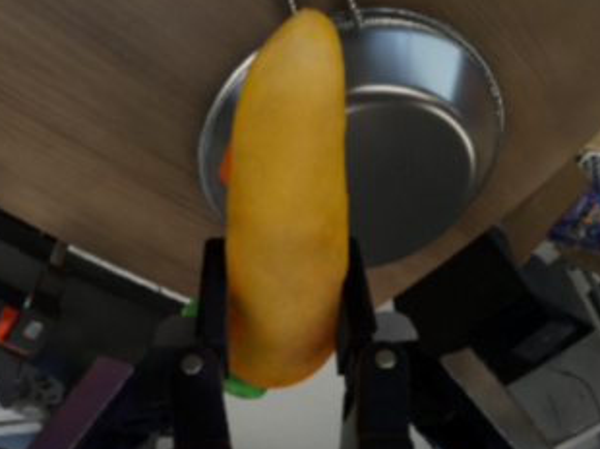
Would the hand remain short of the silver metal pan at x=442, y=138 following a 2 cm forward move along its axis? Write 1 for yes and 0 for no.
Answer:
1
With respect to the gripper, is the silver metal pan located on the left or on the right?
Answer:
right
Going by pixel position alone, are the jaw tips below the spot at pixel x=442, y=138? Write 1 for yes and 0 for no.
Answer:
1
